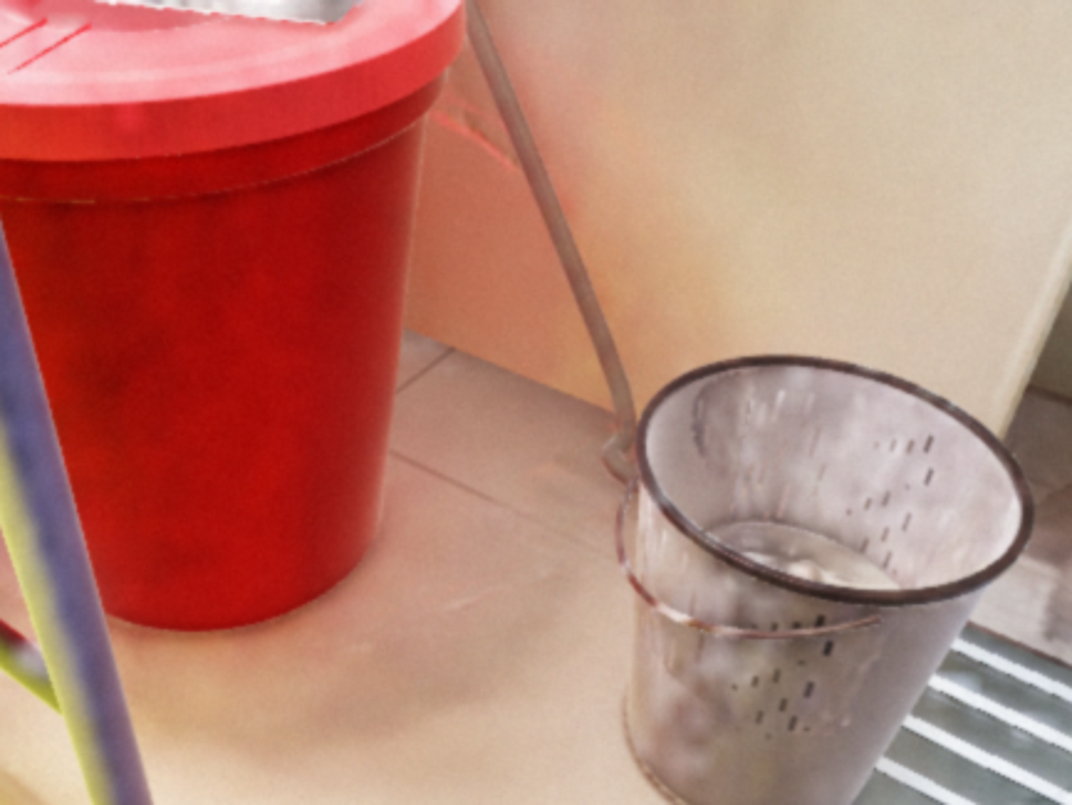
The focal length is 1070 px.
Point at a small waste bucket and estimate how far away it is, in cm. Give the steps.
Location: (902, 486)
Opposite edges: (642, 760), (903, 379)
Apparent size = sqrt((903 - 642)^2 + (760 - 379)^2) = 462 px
True size ≈ 36.8 cm
Distance from the camera = focal length * true size / apparent size = 1070 * 36.8 / 462 = 85.2 cm
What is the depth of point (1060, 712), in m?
0.953
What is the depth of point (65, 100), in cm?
63.4
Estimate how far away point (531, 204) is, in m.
1.220
